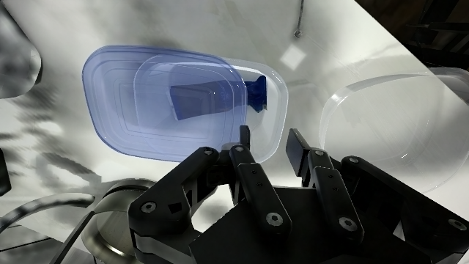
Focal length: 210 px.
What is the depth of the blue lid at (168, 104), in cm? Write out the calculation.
Actual span ≈ 15.7 cm
Opposite edges: (85, 95), (246, 113)
Apparent span = sqrt((246 - 85)^2 + (113 - 95)^2) = 162 px
Depth = focal length * actual span / apparent span = 210 * 15.7 / 162 = 20.4 cm
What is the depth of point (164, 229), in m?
0.076
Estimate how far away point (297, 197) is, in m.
0.093
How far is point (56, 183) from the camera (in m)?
0.364
